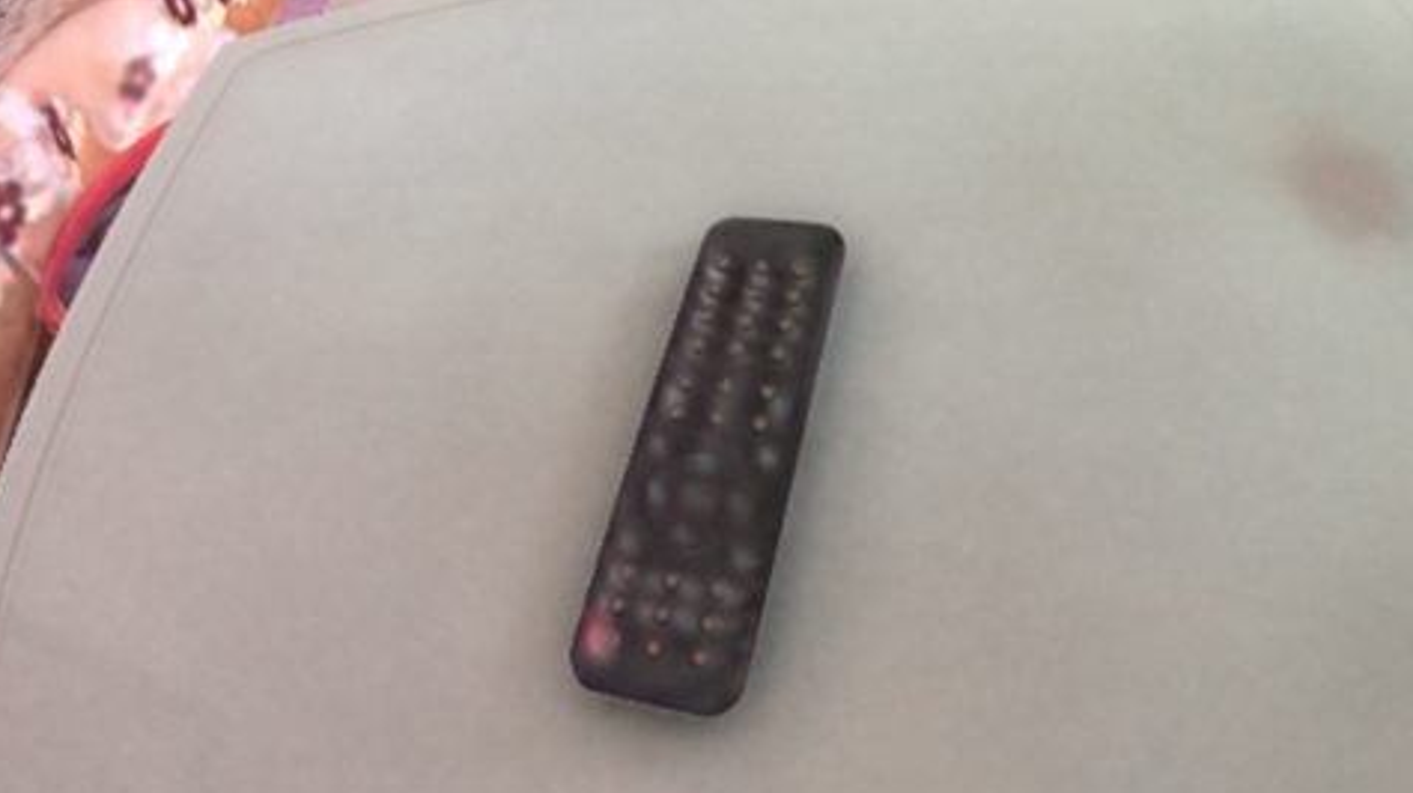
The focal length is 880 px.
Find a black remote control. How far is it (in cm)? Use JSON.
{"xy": [681, 555], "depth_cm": 21.8}
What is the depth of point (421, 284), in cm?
30.3
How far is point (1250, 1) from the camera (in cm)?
35.1
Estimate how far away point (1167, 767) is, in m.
0.192
